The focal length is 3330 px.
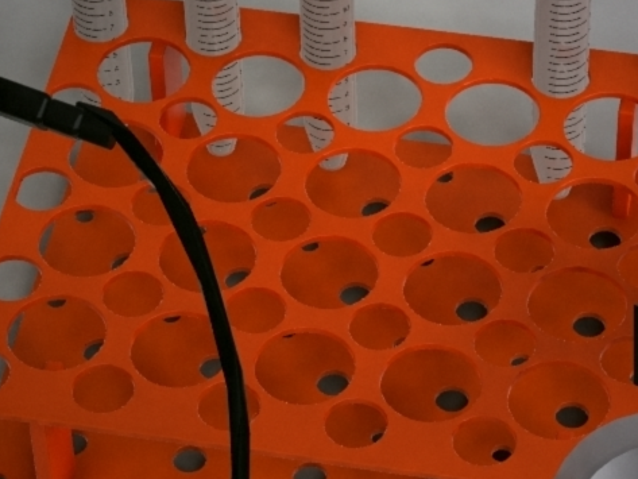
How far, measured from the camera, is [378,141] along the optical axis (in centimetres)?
100.4

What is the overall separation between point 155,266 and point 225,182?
96mm

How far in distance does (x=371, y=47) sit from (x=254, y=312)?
90mm

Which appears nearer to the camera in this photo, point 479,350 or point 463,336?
point 463,336

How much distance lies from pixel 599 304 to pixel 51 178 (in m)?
0.18

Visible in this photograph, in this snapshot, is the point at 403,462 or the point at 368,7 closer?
the point at 403,462

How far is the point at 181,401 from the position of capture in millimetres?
937

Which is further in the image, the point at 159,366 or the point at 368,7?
the point at 368,7

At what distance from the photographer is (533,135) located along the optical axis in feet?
3.29

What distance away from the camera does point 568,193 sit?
105.6cm

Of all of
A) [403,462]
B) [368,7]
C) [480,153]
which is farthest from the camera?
[368,7]

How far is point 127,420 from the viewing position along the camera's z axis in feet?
3.06

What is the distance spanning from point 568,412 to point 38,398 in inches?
6.62

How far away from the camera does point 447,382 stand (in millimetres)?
1005

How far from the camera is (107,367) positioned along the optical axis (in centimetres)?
94.8

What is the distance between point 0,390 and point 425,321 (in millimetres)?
123

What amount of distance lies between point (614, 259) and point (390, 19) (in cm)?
18.4

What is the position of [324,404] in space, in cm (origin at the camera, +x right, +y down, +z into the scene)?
(0.2, 4.6, 93.5)

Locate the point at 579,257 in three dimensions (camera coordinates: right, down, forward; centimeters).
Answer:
(7.6, 0.5, 97.0)

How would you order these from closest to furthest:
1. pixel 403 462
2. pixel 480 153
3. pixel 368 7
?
pixel 403 462 → pixel 480 153 → pixel 368 7

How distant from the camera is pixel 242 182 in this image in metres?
1.06

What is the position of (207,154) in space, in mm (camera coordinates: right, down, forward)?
(-36, -27, 1072)

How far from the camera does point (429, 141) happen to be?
1.08m
